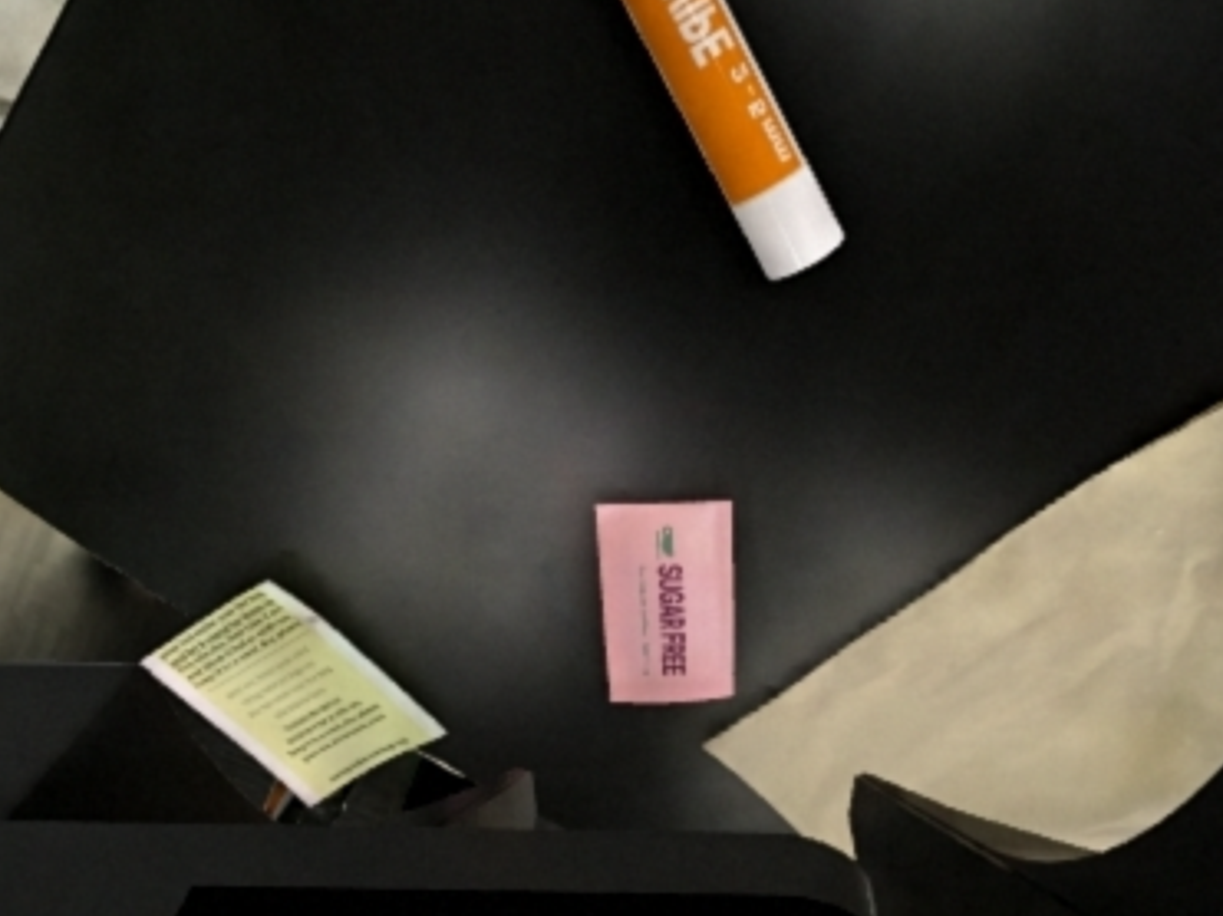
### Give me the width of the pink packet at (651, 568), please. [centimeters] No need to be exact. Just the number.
3

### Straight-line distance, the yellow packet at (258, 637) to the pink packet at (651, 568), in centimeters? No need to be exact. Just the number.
10

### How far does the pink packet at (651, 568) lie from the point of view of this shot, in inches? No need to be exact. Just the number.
9

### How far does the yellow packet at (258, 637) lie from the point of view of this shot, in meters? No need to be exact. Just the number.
0.23

